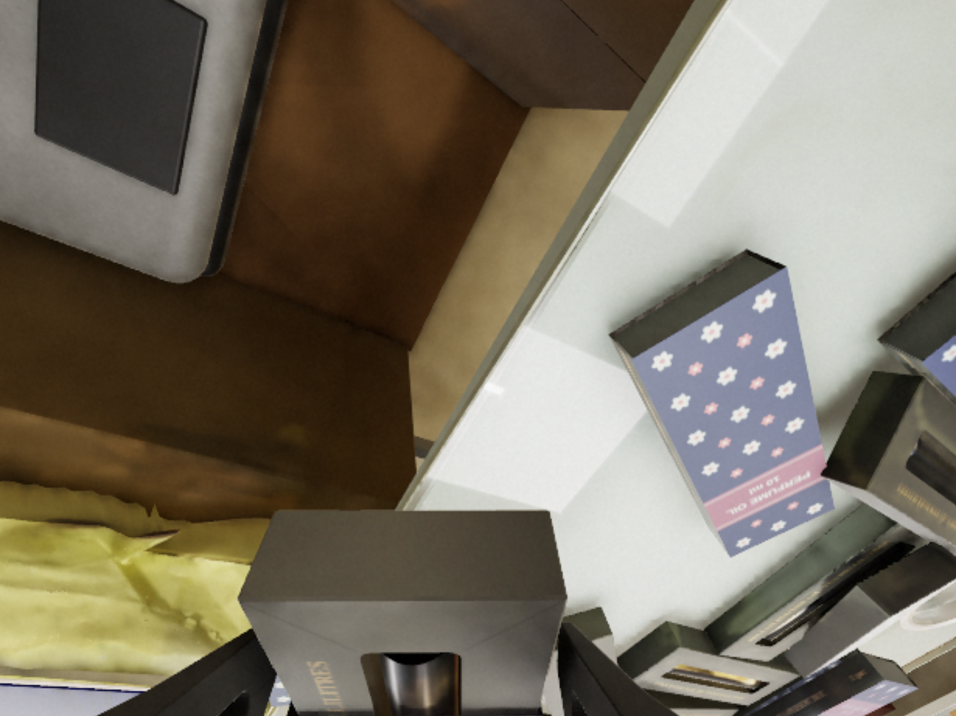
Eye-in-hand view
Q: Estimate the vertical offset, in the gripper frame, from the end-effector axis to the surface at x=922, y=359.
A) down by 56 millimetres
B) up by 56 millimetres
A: B)
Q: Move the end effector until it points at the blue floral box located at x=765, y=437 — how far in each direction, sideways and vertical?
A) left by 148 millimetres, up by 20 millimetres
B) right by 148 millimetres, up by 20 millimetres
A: B)
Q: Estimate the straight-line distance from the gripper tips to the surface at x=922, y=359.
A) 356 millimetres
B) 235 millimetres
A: B)
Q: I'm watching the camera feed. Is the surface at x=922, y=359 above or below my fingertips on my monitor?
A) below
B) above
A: B)
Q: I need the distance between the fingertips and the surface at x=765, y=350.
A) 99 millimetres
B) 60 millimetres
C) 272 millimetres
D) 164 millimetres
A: D)
